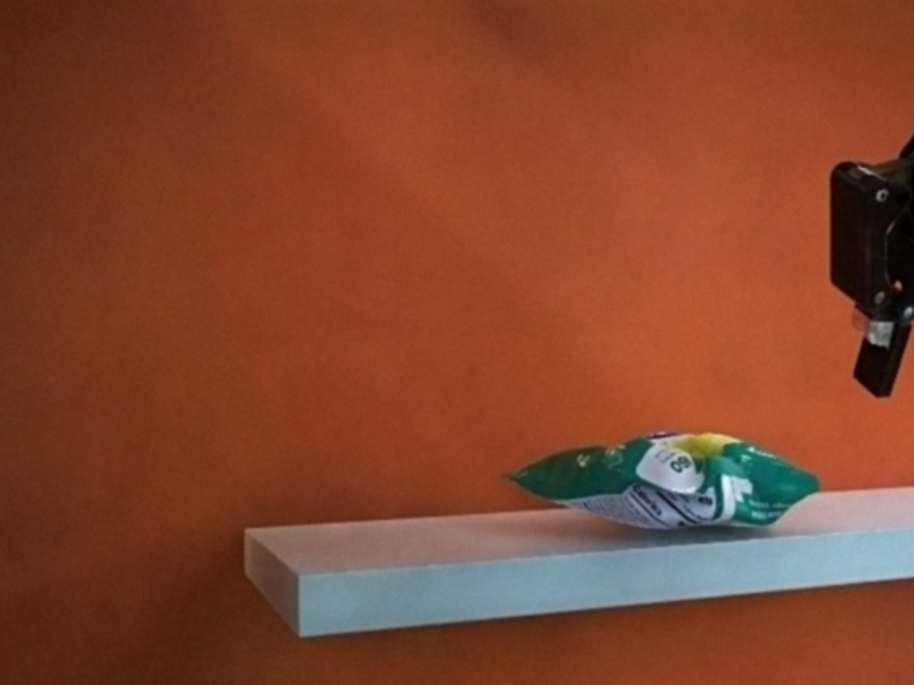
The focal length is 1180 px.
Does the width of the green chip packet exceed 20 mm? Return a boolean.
true
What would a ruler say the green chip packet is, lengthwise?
about 175 mm
